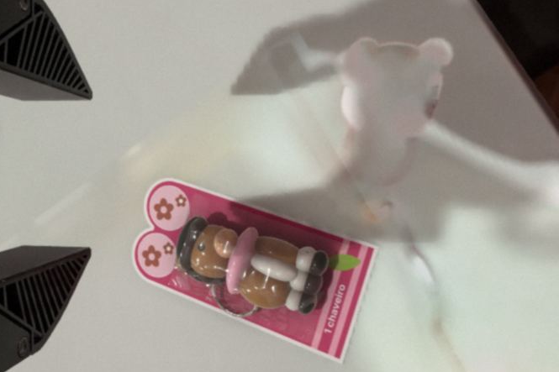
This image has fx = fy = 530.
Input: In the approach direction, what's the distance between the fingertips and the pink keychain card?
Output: Approximately 0.062 m.
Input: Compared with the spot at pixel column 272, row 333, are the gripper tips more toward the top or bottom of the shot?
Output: The gripper tips are closer to the top edge than the spot at pixel column 272, row 333.
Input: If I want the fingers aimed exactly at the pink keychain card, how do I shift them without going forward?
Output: Move 0.075 m right and 0.038 m down to align with the pink keychain card.
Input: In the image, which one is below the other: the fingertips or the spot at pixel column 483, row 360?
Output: The spot at pixel column 483, row 360 appears below the fingertips in the image.
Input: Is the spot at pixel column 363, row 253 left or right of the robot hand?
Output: Right, that's it.
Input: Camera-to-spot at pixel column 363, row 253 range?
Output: That's 0.256 m.
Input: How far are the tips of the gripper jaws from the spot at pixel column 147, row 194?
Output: The spot at pixel column 147, row 194 is 0.105 m away.
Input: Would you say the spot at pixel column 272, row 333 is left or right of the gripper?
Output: Going by the photo, right.
